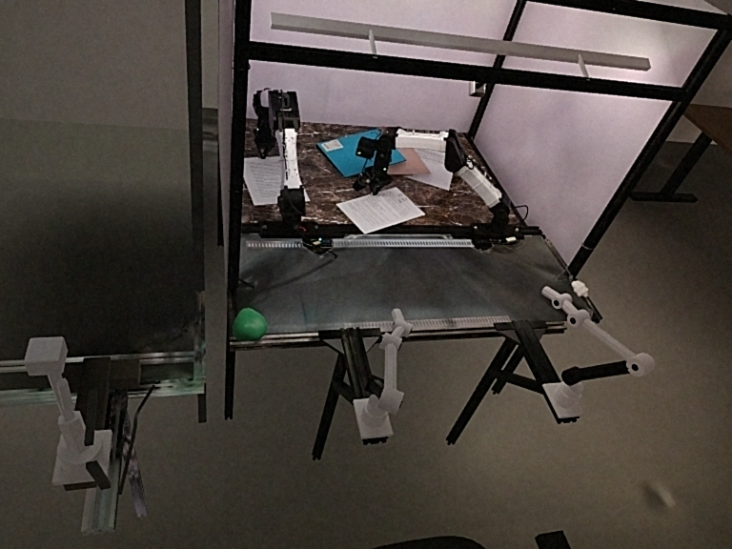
The range from the camera to the surface at (503,199) is 1.99 m.
The actual distance between the surface at (520,272) and the white paper at (396,202) is close to 0.54 m.
Ranking the white paper at (396,202) and the surface at (496,299) by depth, the farther comes out as the white paper at (396,202).
The distance between the lens and the surface at (374,141) is 1.98 m.
The depth offset of the surface at (520,272) relative to the surface at (376,437) is 0.60 m.
The surface at (373,168) sits 2.03 m from the camera.
The distance from the camera to the surface at (387,181) is 2.03 m.
